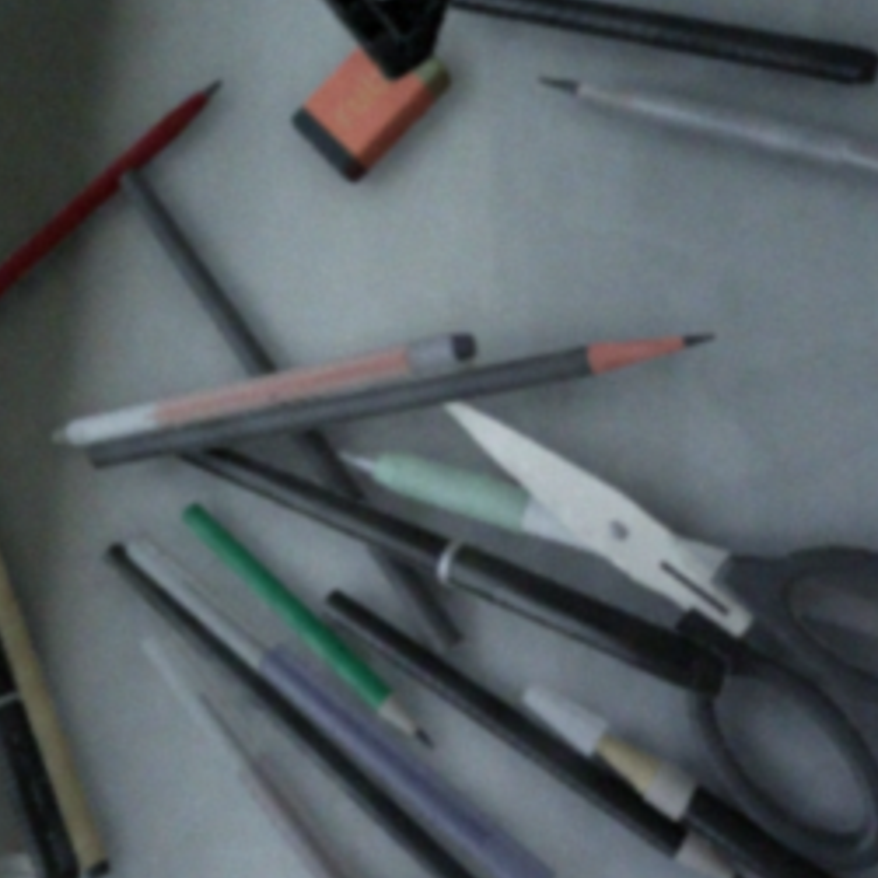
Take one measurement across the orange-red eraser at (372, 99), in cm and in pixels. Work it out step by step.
Real size ≈ 2.9 cm
Endpoints: (339, 66), (405, 132)
Size in pixels = √((405 − 339)² + (132 − 66)²) = 93 px
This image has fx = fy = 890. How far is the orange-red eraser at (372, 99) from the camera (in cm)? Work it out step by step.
Depth = focal length × real size / size in pixels = 890 × 2.9 / 93 = 27.8 cm
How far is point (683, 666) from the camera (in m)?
0.18
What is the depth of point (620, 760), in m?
0.20
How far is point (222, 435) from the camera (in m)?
0.24
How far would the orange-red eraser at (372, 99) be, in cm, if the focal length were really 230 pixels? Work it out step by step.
Depth = focal length × real size / size in pixels = 230 × 2.9 / 93 = 7.2 cm
